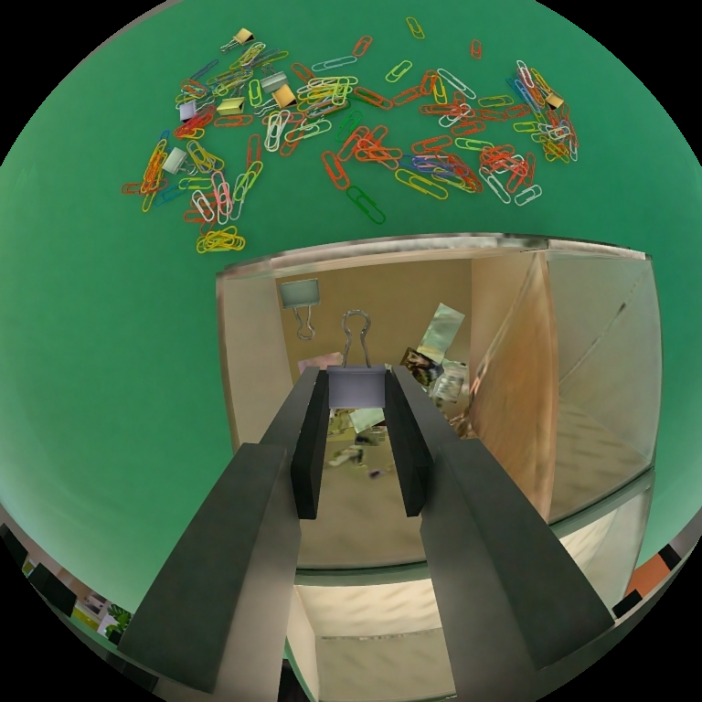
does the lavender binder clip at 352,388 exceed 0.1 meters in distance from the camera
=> No.
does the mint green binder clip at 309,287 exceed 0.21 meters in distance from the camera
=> No.
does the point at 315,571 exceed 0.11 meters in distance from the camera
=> No.
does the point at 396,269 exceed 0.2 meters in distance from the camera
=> No.
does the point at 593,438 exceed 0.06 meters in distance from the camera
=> Yes.
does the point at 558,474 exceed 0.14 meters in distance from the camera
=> No.
